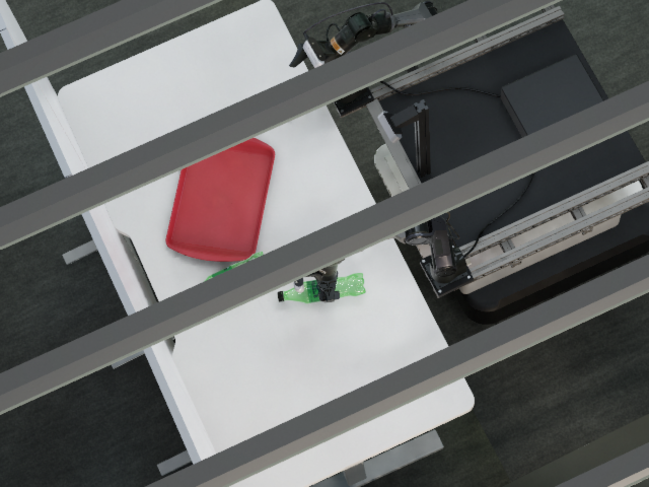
Distance of the surface at (362, 44) from camera < 300 cm? Answer yes or no.
Answer:
No
Find how much deeper the surface at (302, 30) is than the surface at (414, 316) in this image. A rough figure will do.
Answer:
118 cm
Where along the depth axis is the surface at (190, 90), counting from the camera? A rough figure will do.
Answer:
480 cm
